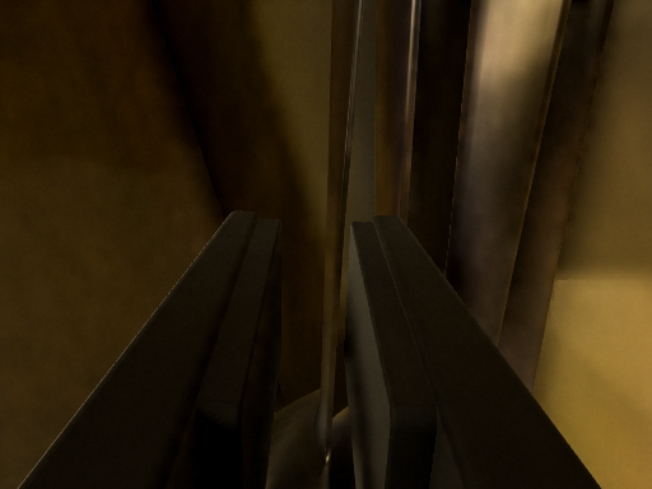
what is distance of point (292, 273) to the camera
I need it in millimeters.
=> 128 mm
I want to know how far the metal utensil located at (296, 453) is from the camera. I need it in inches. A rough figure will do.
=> 4 in
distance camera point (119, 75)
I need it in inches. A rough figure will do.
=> 5 in
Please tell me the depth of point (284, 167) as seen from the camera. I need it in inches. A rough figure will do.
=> 5 in
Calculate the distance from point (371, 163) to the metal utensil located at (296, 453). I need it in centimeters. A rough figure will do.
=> 6 cm
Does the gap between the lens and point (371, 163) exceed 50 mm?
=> yes
